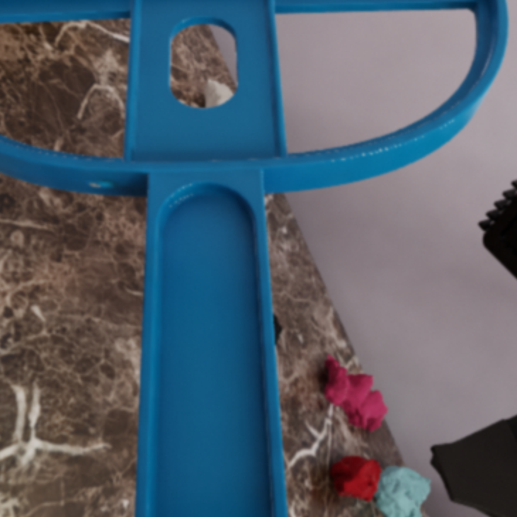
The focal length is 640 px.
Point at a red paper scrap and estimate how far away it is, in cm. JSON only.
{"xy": [350, 482], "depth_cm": 45.9}
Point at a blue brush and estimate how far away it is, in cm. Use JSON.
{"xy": [211, 207], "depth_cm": 9.9}
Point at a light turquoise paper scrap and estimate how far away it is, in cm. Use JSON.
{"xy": [400, 509], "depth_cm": 51.2}
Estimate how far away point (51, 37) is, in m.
0.384
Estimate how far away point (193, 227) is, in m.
0.098
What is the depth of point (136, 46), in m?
0.114
